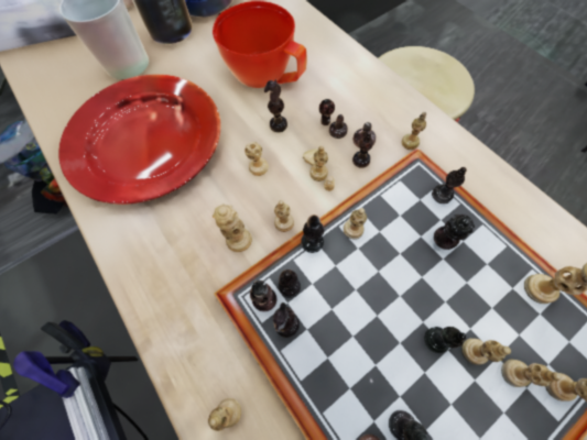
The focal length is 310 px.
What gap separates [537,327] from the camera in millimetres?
368

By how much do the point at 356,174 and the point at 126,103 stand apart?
1.377 ft

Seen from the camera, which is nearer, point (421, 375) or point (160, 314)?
point (421, 375)

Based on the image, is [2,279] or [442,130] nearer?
[442,130]

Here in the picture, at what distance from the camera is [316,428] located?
0.336m

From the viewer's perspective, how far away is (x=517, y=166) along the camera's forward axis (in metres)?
1.622

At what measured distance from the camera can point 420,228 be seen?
0.425 m

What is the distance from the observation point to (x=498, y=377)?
0.348 metres

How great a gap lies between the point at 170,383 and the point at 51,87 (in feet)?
1.904

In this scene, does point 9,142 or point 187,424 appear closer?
point 187,424

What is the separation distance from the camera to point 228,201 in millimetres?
474

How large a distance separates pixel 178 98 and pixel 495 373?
1.999 feet

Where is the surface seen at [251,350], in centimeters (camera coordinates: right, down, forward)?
(-5.0, 15.8, 37.5)

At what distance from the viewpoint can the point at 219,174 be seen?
19.48 inches

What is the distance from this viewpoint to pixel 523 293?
385 mm

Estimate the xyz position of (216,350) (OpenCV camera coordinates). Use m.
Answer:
(-0.096, 0.164, 0.389)

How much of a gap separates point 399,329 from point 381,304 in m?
0.035
